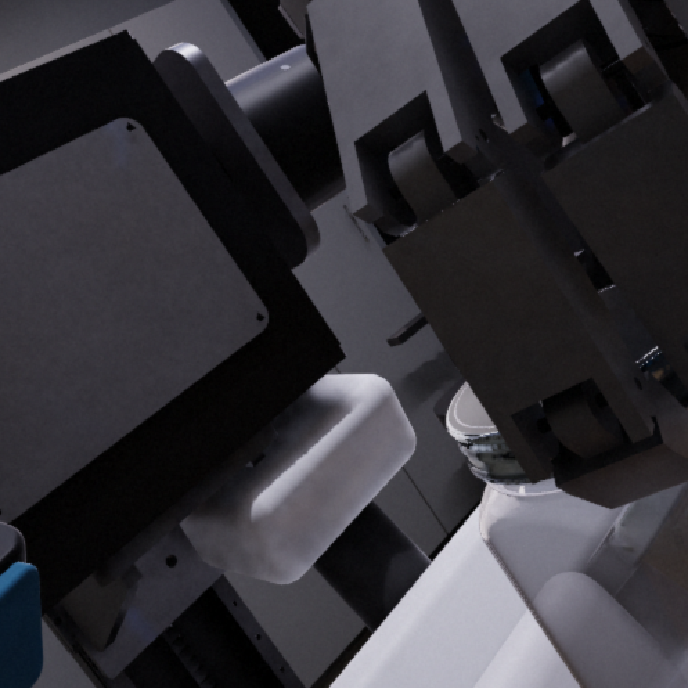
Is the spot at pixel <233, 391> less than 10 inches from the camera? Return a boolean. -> false
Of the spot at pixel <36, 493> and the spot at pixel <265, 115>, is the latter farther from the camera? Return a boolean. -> true
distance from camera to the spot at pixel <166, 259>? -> around 22.6 inches
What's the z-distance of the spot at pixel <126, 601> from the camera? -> around 23.1 inches
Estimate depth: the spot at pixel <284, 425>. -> around 25.8 inches
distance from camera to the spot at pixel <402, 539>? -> around 26.5 inches
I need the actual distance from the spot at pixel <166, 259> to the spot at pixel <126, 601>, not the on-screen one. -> around 9.1 inches
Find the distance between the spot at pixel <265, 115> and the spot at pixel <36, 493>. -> around 13.3 inches
